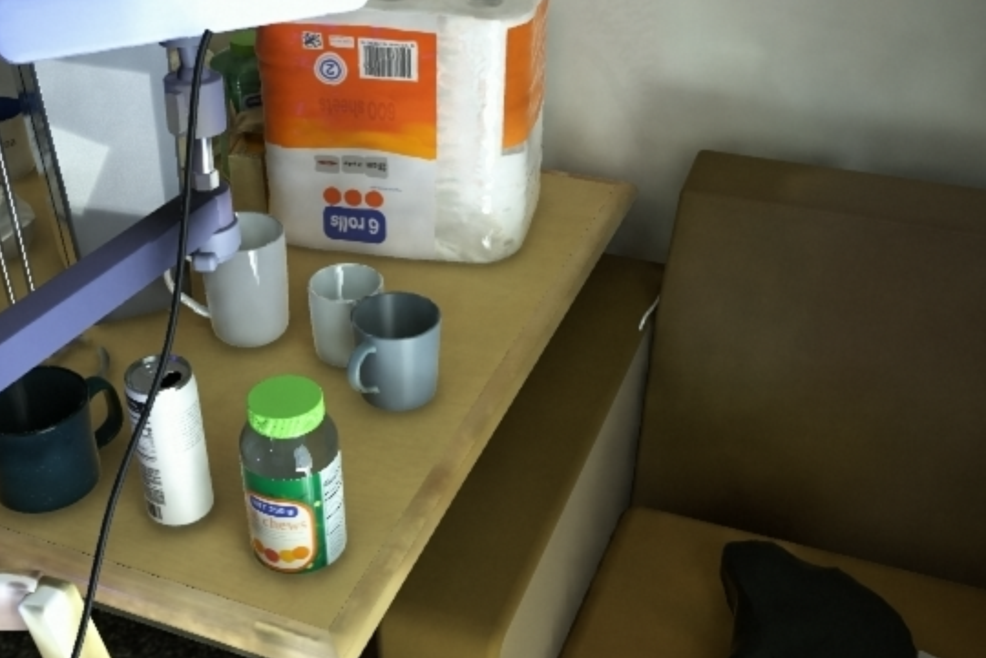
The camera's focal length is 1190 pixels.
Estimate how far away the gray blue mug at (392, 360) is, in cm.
120.0
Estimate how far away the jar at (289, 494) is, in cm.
95.0
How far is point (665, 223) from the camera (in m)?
1.615
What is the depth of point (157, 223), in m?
0.566
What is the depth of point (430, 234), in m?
1.393
